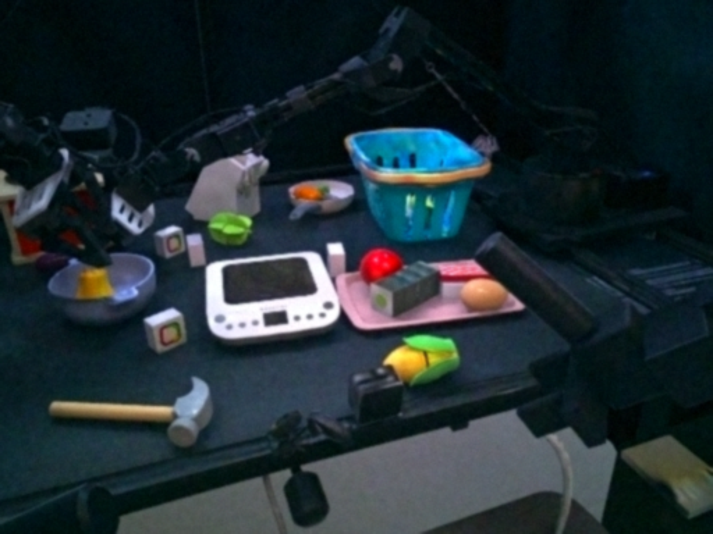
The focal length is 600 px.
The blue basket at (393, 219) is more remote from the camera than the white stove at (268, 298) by 8 in.
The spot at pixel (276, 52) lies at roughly 45 in from the camera.
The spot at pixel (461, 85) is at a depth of 51 in.
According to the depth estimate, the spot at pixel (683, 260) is 34 in from the camera.
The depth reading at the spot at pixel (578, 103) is 43 in.
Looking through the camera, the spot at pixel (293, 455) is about 21 in away.
